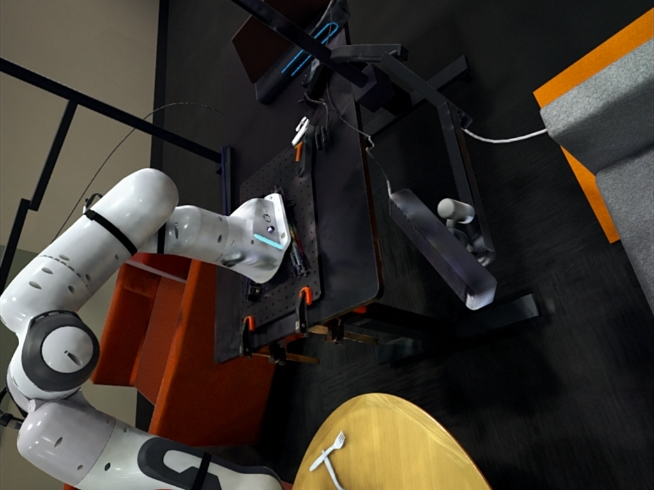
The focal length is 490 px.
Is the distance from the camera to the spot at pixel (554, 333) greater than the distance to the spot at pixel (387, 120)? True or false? False.
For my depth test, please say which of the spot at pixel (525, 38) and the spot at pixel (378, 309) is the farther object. The spot at pixel (525, 38).
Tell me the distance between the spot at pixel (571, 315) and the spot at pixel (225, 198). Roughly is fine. 1.1 m.
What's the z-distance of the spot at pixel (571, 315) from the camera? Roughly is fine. 1.4 m.
